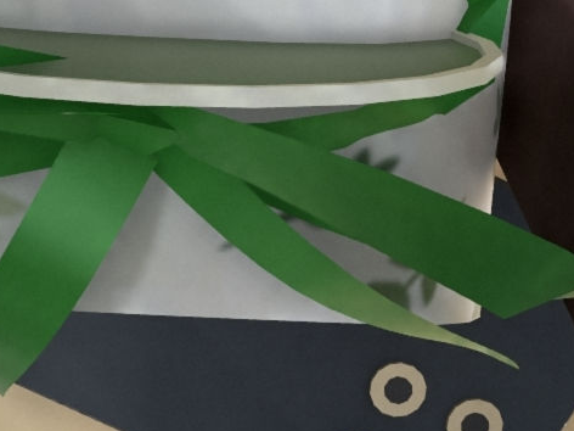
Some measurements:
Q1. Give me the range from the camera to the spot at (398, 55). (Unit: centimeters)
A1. 5

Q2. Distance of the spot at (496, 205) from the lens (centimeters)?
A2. 16

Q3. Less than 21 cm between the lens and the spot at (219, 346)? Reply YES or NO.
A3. YES

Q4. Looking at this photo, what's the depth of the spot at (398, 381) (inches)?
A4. 7

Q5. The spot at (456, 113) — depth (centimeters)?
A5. 6

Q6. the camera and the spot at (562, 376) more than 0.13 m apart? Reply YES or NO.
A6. YES

